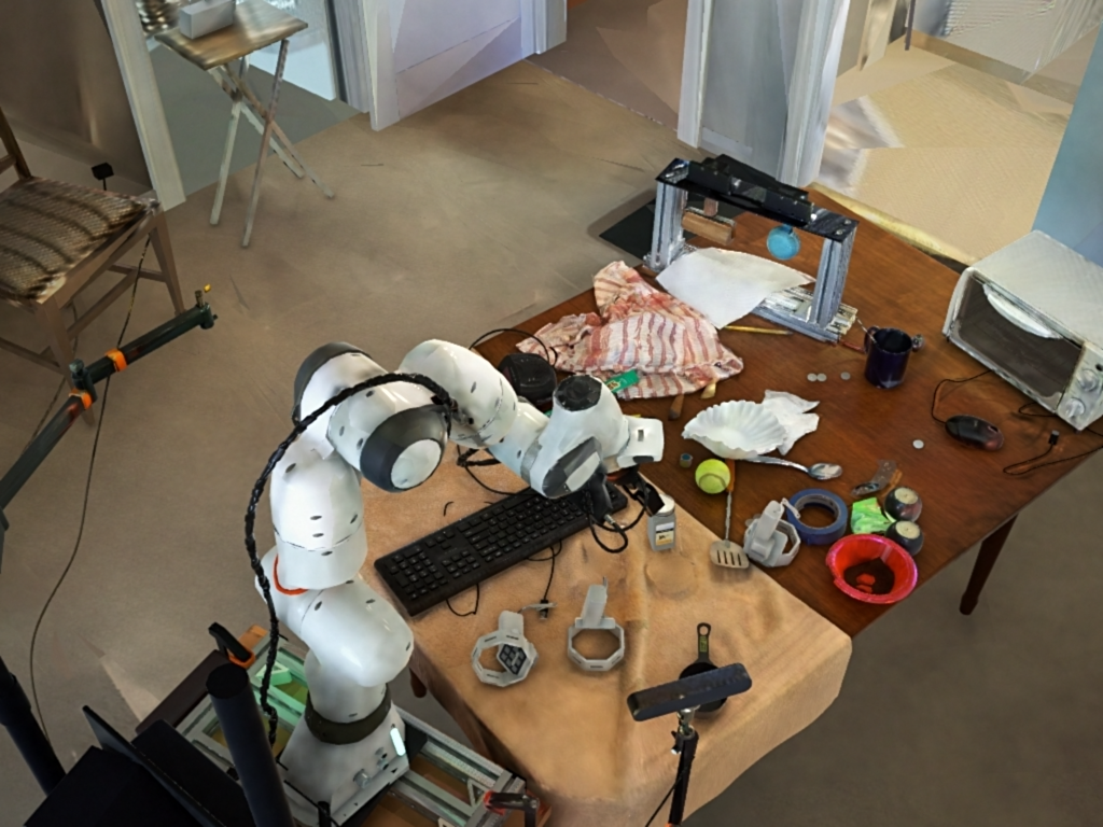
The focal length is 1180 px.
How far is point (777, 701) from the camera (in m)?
1.892
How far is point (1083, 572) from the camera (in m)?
3.066
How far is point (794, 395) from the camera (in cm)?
239.1
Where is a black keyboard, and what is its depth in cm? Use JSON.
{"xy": [435, 569], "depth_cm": 204.2}
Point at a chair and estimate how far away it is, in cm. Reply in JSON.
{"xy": [73, 263], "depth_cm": 321.2}
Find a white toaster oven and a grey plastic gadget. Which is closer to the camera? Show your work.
White toaster oven: pixel (1037, 347), depth ≈ 229.1 cm
Grey plastic gadget: pixel (596, 610), depth ≈ 188.2 cm
Depths: 188.2 < 229.1
Closer to the camera: grey plastic gadget
